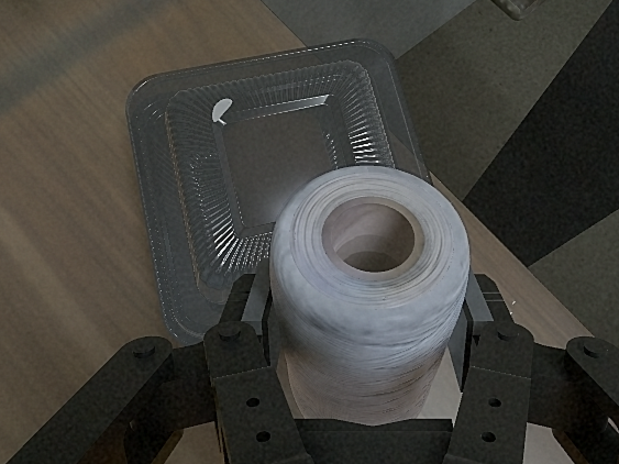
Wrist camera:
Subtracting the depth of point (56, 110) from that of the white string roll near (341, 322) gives -25.2cm.
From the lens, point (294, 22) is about 96.2cm away.
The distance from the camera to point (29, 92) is 37.8cm.
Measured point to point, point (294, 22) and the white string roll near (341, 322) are 91.9cm apart.
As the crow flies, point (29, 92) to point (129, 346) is 30.3cm.
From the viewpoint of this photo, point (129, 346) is 13.4cm away.
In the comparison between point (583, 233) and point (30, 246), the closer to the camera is point (30, 246).
